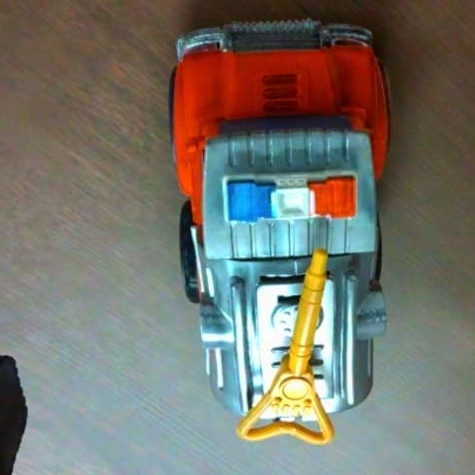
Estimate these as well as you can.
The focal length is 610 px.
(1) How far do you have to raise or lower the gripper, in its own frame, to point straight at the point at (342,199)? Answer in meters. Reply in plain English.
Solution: For the arm to point straight at the point at (342,199), its up/down shift in the gripper's frame is 0.012 m up.
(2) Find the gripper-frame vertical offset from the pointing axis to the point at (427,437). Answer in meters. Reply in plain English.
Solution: The up/down move of the end effector in its own frame that lines it up with the point at (427,437) is 0.132 m down.
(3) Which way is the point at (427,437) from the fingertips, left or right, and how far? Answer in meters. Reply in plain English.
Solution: Laterally, the point at (427,437) lies away from the gripper tips by 0.056 m right.
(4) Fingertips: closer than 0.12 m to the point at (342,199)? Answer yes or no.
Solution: Yes
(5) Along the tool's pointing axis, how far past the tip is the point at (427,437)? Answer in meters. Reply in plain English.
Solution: Along where the gripper points, the separation between its tips and the point at (427,437) is 0.105 m.
